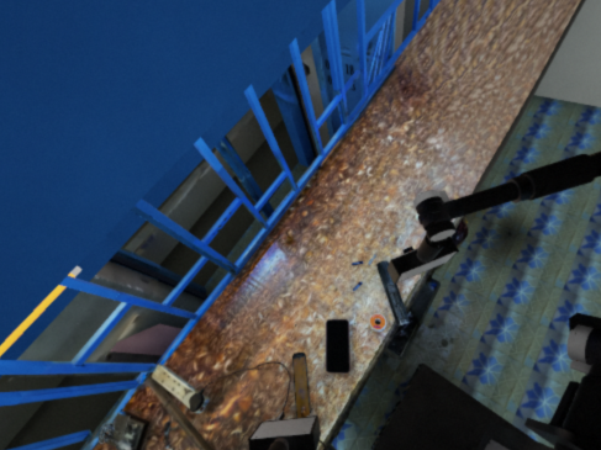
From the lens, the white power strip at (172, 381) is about 0.889m away.
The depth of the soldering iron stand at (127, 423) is 0.840m.
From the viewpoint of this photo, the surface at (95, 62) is 0.481m away.
